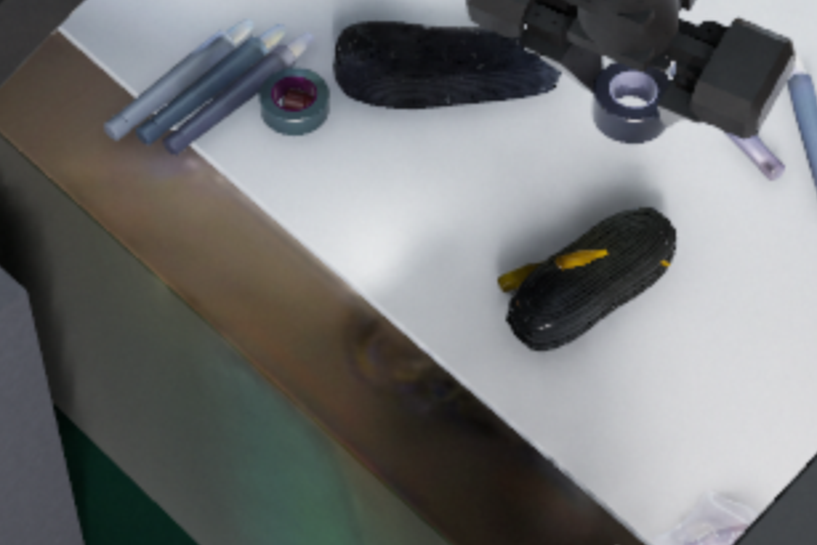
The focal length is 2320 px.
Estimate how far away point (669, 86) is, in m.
1.327
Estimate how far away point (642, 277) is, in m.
1.379
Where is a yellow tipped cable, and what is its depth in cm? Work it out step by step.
Position in the image: (624, 261)
Opposite edges: (508, 323), (675, 233)
Size in pixels = sqrt((675 - 508)^2 + (323 - 233)^2) = 190 px
Actual size: about 11.7 cm
Distance from the camera = focal length * actual size / size in pixels = 2320 * 11.7 / 190 = 142.9 cm
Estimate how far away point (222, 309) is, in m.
1.389
